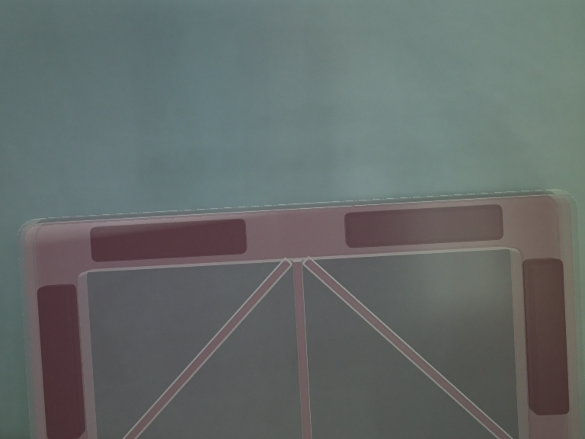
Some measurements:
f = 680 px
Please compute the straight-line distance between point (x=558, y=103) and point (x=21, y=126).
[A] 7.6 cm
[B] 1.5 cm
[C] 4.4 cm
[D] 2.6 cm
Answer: A
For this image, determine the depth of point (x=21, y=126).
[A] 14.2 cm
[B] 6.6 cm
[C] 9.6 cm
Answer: C
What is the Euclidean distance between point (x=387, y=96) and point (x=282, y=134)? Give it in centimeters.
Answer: 1.6 cm
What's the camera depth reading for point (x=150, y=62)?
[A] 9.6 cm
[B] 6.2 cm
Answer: A
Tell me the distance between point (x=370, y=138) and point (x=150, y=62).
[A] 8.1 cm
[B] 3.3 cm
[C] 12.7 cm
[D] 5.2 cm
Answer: B
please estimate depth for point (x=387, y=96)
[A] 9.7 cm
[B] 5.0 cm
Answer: A
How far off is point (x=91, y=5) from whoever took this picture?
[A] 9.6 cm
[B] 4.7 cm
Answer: A
